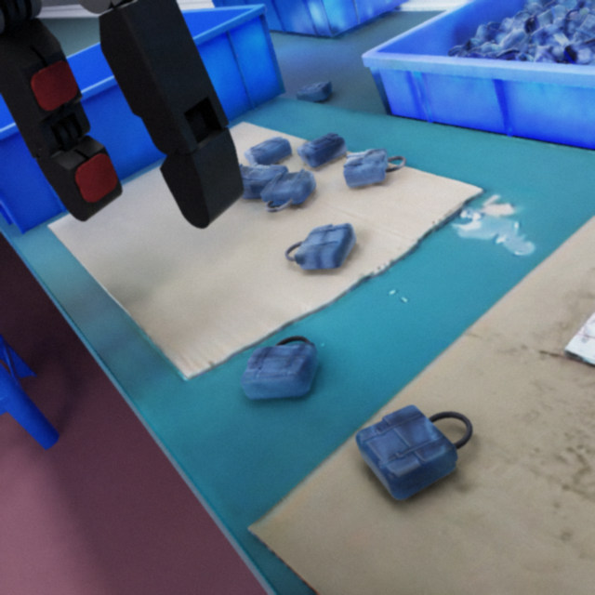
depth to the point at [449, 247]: 52.2 cm
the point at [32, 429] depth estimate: 171.9 cm
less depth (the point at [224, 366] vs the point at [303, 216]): The point at [224, 366]
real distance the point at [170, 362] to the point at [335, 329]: 12.0 cm
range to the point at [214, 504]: 38.4 cm
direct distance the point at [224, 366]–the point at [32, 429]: 138.5 cm
